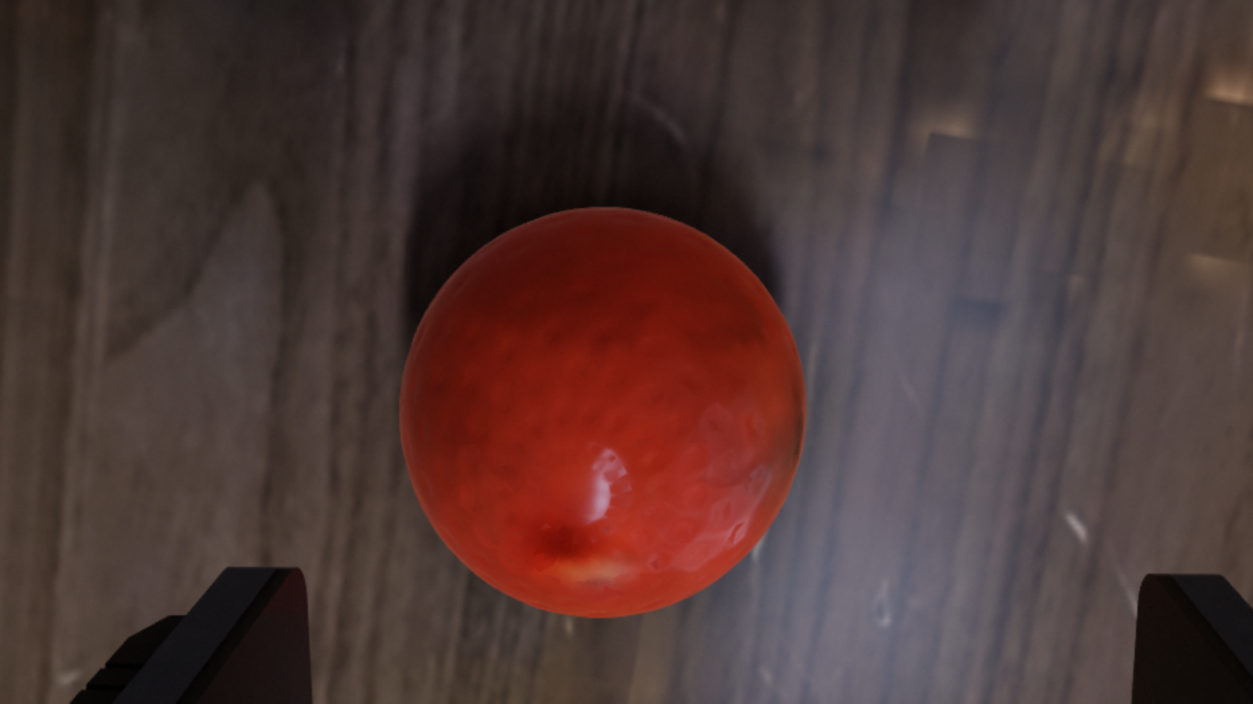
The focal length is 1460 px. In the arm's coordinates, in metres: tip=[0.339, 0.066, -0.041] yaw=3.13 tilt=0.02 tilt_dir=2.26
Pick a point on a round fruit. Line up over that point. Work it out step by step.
Round fruit: at (613, 480)
Spot straight below the gripper: (713, 506)
Offset right in the picture ≈ -0.012 m
Offset up in the picture ≈ 0.006 m
Picture right, in the arm's axes = (cos(yaw), sin(yaw)) = (cos(3.13), sin(3.13)) = (-1.000, 0.012)
Picture up, in the arm's axes = (-sin(yaw), cos(yaw)) = (-0.012, -1.000)
Move = offset right * picture right + offset up * picture up = -0.012 * (-1.000, 0.012) + 0.006 * (-0.012, -1.000) = (0.012, -0.006) m
New position = tip + move = (0.339, 0.066) + (0.012, -0.006) = (0.351, 0.060) m
Length of the move = sqrt(0.012^2 + (-0.006)^2) = 0.013 m
Lined up to begin with (within 0.02 m)? 0.013 < 0.02, so yes
